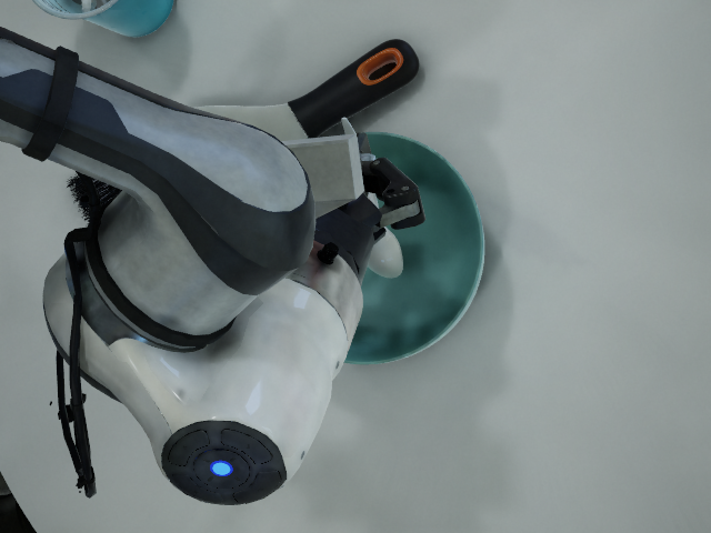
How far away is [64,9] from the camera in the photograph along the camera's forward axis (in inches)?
60.35

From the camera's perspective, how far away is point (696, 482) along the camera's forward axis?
1.434 m

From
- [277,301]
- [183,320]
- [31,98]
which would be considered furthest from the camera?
[277,301]

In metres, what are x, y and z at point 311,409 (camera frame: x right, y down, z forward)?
(-0.025, 0.081, 1.153)

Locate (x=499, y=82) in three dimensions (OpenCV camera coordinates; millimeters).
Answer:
(108, -138, 1519)

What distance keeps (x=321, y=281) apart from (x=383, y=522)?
33.2cm

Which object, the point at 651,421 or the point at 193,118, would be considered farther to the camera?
the point at 651,421

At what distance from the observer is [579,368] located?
1.470 m

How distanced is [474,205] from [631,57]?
172 mm

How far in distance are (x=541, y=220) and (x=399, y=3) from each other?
0.205 metres

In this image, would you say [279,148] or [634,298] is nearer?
[279,148]

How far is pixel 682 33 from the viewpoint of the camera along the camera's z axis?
1.485 meters

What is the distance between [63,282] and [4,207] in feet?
1.620

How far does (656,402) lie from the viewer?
145.0 centimetres

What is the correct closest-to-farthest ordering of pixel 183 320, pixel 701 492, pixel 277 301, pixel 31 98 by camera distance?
pixel 31 98
pixel 183 320
pixel 277 301
pixel 701 492

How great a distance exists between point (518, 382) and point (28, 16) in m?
0.506

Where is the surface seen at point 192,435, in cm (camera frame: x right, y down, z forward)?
(-9.0, 9.3, 111.4)

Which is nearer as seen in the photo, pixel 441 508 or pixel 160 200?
pixel 160 200

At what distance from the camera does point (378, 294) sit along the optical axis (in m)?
1.518

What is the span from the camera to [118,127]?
106.7 cm

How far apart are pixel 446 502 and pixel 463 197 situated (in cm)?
22.4

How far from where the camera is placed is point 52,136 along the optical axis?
41.37 inches

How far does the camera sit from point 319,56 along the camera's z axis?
1564 millimetres
